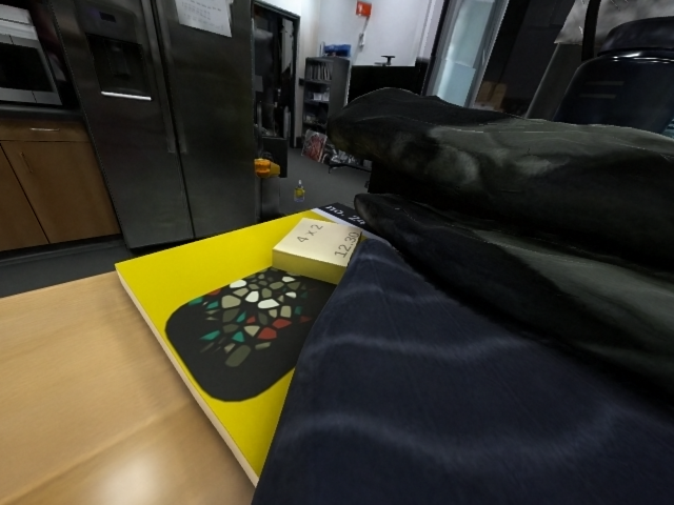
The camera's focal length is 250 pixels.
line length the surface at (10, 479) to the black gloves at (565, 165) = 196 millimetres
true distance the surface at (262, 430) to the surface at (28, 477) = 60 millimetres
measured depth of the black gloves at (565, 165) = 97 millimetres
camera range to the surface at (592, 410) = 61 millimetres
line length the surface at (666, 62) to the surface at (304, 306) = 350 millimetres
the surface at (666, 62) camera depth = 208 millimetres
